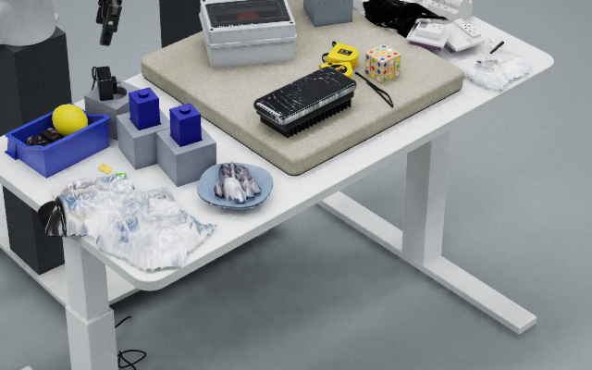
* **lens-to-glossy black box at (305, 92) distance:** 11 feet.
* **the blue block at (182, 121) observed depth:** 11 feet.
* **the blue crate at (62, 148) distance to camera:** 11 feet.
